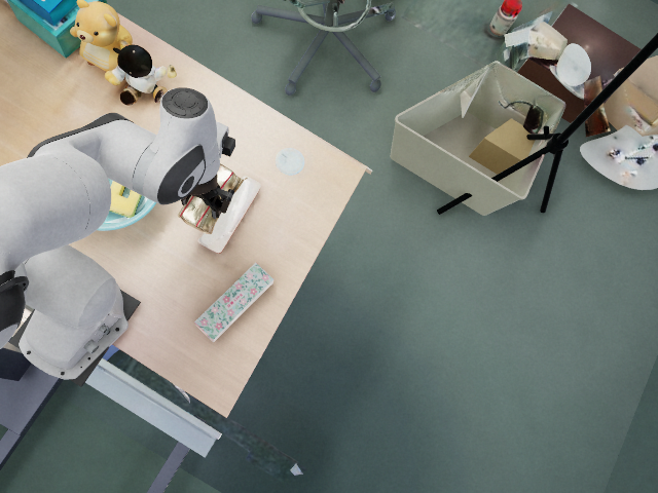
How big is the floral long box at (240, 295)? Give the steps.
True span ≈ 18.0 cm
Opposite edges: (203, 332), (265, 271)
Apparent span = √((265 - 203)² + (332 - 271)²) = 87 px
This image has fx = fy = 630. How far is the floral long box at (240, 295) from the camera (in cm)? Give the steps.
Distance from the camera = focal length × true span / apparent span = 630 × 18.0 / 87 = 130.3 cm
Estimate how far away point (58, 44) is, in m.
1.41
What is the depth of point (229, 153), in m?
1.16
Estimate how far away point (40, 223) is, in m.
0.67
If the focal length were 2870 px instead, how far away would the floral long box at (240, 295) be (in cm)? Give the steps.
Distance from the camera = focal length × true span / apparent span = 2870 × 18.0 / 87 = 593.8 cm
